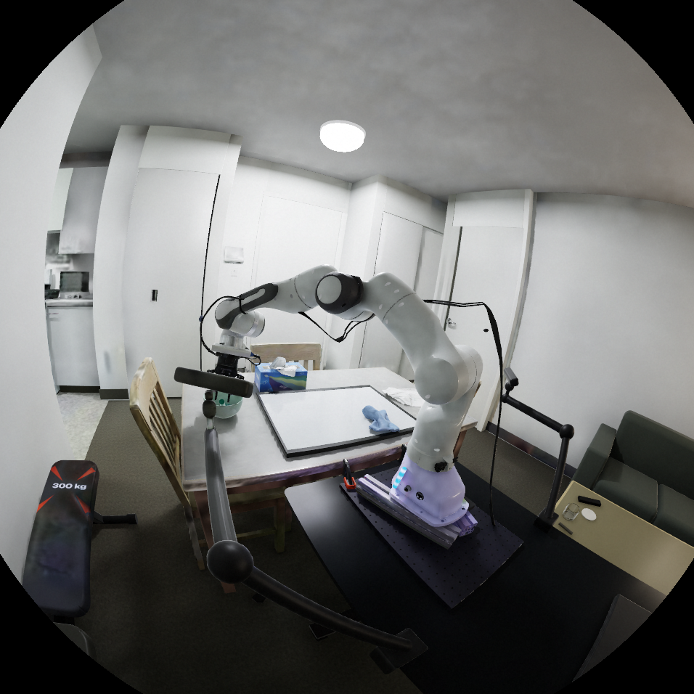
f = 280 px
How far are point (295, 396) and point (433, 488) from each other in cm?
74.8 centimetres

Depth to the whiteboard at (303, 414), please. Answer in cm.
104.0 centimetres

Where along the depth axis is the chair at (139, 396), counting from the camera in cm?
68.6 centimetres

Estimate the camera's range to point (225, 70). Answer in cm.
94.9 centimetres

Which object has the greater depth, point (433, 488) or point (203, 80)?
Point (203, 80)

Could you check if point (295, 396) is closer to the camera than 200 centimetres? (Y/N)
Y

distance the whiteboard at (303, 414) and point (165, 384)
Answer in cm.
193.7 centimetres

